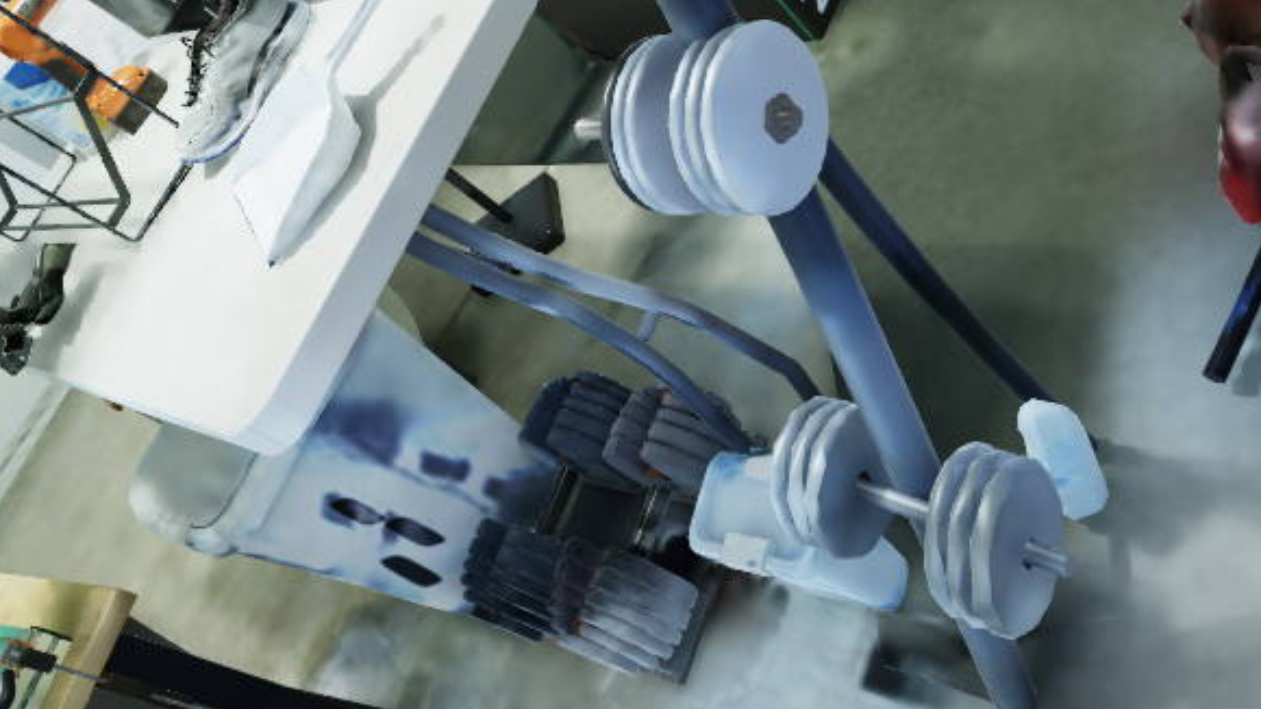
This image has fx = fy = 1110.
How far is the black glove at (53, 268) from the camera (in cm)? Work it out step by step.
Real span ≈ 10.7 cm
Endpoints: (29, 317), (66, 243)
Apparent span = √((66 - 29)² + (317 - 243)²) = 83 px
Distance from the camera = focal length × real span / apparent span = 1110 × 10.7 / 83 = 143.1 cm
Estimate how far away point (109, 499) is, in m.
3.154
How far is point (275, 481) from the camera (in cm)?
156.3
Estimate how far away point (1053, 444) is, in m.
1.275
